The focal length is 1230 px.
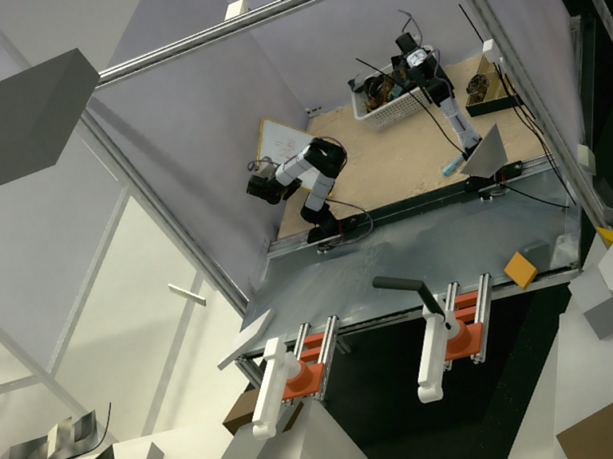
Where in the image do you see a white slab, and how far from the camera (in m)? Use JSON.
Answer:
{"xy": [255, 331], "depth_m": 4.039}

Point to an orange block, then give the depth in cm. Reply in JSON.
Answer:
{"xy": [516, 273], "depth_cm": 355.6}

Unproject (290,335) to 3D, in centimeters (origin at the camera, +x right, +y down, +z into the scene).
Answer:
(-5.0, 34.2, 395.9)

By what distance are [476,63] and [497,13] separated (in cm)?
105.1

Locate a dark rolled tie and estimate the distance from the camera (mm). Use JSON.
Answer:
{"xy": [480, 89], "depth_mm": 4243}

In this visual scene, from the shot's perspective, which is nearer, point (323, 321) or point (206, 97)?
point (323, 321)

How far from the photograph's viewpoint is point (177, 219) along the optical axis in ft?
13.221

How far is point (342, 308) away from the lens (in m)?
3.913

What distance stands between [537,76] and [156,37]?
1.309 meters

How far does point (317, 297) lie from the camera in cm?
402.8

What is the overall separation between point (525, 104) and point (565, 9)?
1.216 meters

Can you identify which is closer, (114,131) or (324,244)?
(114,131)

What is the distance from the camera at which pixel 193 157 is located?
414.7cm

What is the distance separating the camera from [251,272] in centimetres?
425.1

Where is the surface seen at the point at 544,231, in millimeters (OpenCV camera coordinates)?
(703, 6, 3643)

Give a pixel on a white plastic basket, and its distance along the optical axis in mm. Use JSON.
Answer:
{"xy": [359, 107], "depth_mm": 4585}

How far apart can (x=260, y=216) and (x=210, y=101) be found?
44.5cm

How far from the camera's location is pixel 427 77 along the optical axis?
12.513 feet

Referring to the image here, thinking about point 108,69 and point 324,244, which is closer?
point 108,69

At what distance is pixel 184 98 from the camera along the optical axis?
165.43 inches

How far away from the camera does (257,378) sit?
410.7cm
